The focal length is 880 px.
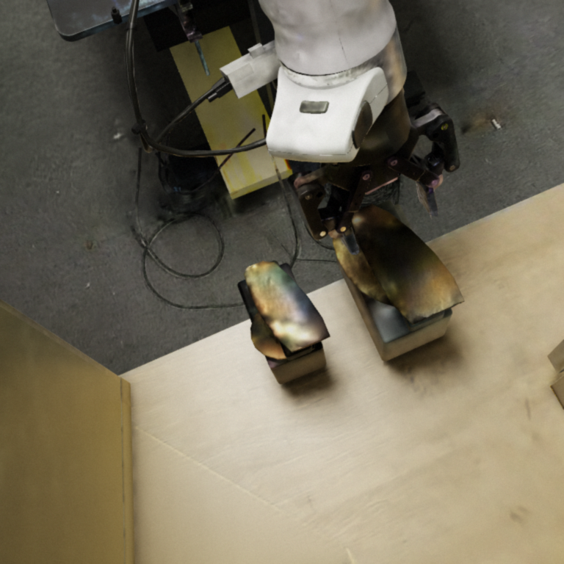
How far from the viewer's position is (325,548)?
0.871 metres

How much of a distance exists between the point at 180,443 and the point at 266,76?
1.316 feet

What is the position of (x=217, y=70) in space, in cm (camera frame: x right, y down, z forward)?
(-13.8, -45.4, 190.0)

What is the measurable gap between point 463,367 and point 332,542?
8.67 inches

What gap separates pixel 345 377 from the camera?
36.06 inches

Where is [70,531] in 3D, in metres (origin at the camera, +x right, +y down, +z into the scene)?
(-0.167, 0.197, 0.698)

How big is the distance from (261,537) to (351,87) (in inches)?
18.87

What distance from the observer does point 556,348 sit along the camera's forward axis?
2.687 ft

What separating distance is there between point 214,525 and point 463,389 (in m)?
0.288

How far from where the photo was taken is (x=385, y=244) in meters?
0.816

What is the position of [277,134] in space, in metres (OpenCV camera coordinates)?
(-0.003, -0.104, 0.618)

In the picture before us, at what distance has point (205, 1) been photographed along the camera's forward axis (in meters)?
1.847

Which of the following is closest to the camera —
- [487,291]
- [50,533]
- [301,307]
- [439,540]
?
[50,533]

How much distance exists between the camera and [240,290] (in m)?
0.852

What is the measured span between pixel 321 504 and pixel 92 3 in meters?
0.748

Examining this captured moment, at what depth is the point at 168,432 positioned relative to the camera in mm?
916

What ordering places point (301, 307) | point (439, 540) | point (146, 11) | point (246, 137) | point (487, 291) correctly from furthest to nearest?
point (246, 137), point (146, 11), point (487, 291), point (439, 540), point (301, 307)

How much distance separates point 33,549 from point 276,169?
127.6cm

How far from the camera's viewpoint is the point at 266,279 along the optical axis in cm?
81.8

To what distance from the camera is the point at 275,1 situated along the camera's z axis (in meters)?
0.569

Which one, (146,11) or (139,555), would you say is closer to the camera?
(139,555)

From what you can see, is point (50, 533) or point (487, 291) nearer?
point (50, 533)
